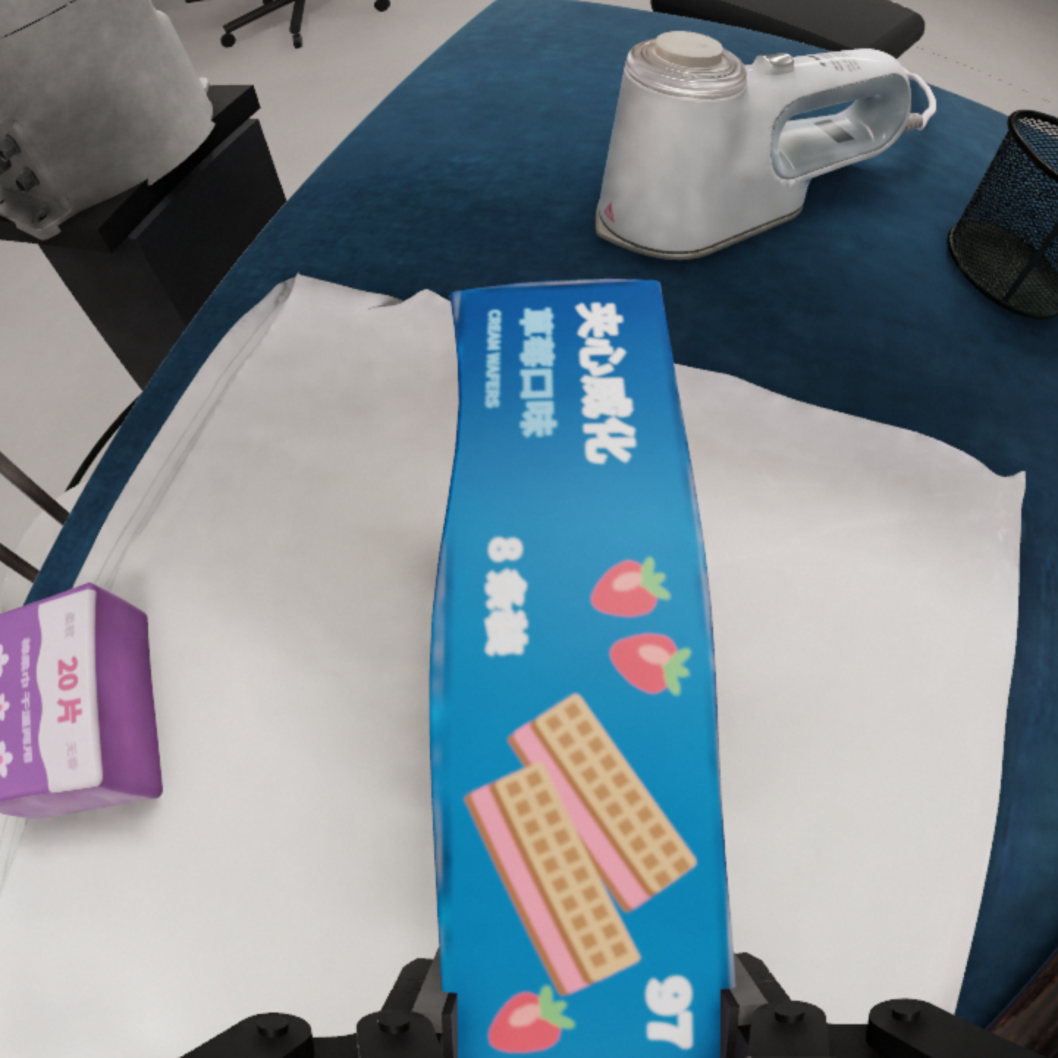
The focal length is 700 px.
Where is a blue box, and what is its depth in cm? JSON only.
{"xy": [573, 407], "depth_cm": 15.0}
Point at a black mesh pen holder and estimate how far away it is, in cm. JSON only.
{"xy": [1017, 283], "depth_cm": 30.6}
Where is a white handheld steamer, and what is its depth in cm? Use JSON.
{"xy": [706, 138], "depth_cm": 27.0}
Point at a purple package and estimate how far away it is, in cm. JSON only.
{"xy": [81, 718], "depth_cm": 19.3}
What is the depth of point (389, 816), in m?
0.218
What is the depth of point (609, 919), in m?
0.110
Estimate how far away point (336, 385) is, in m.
0.285
